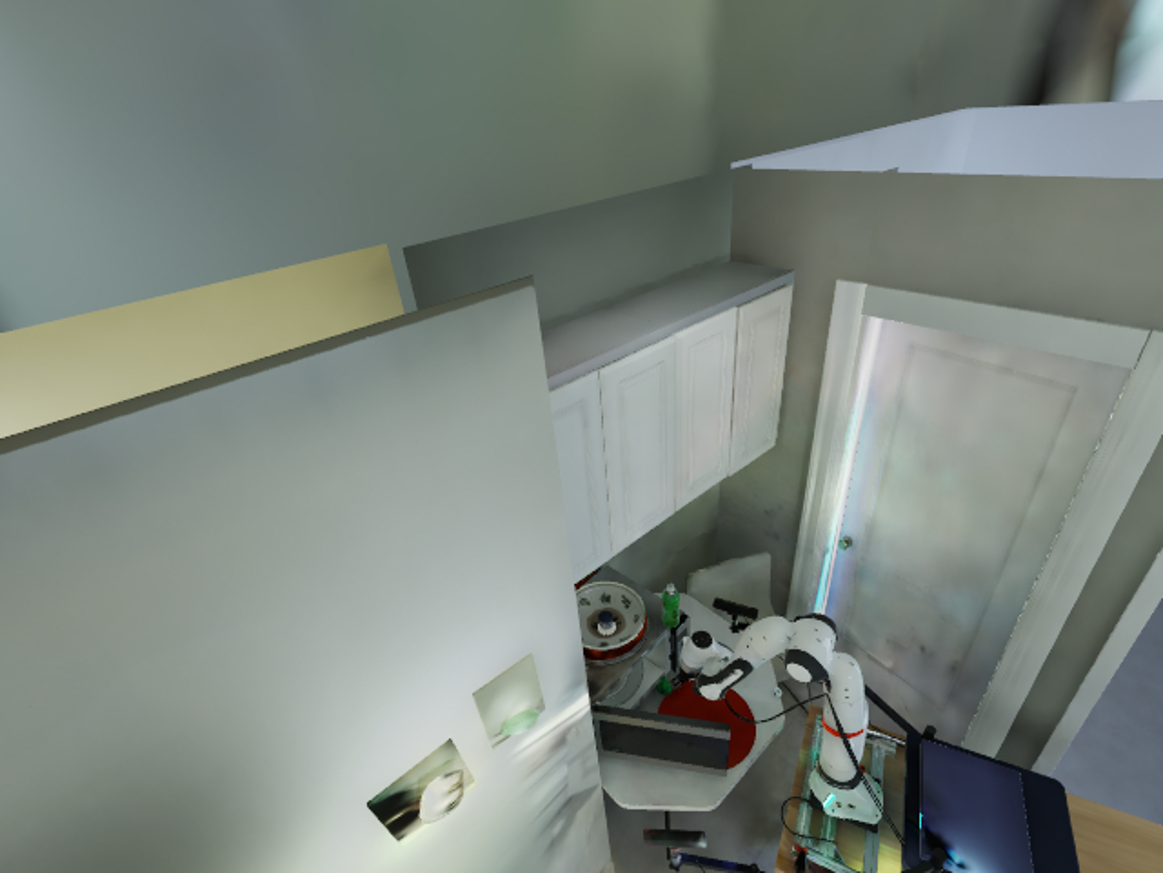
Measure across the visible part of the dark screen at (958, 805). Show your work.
Actual span ≈ 29.4 cm
Opposite edges: (919, 805), (1024, 805)
Span in the image = 1024 - 919 = 105 px
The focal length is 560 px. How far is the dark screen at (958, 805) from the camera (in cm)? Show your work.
Distance from the camera = focal length · actual span / span in the image = 560 · 29.4 / 105 = 156.8 cm
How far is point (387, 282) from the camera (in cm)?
160.2
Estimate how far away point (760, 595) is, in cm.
295.4
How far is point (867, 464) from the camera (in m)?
2.483
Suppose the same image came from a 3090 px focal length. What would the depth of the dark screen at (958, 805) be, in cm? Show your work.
Distance from the camera = focal length · actual span / span in the image = 3090 · 29.4 / 105 = 865.2 cm
